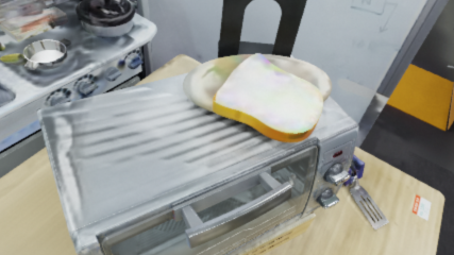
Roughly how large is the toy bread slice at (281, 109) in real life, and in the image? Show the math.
Physical size ≈ 13.5 cm
Opposite edges: (227, 77), (314, 128)
Size in the image = √((314 − 227)² + (128 − 77)²) = 101 px
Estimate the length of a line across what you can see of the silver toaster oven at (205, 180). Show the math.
Physical size ≈ 38.6 cm
Opposite edges: (65, 218), (357, 140)
Size in the image = √((357 − 65)² + (218 − 140)²) = 302 px
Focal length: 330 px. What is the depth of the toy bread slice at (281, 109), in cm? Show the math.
Depth = focal length × physical size ÷ size in the image = 330 × 13.5 ÷ 101 = 44.1 cm
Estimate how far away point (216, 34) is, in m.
1.340
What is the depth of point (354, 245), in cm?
63.7
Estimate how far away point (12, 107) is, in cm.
67.9
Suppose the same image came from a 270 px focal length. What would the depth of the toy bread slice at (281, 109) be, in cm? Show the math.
Depth = focal length × physical size ÷ size in the image = 270 × 13.5 ÷ 101 = 36.1 cm
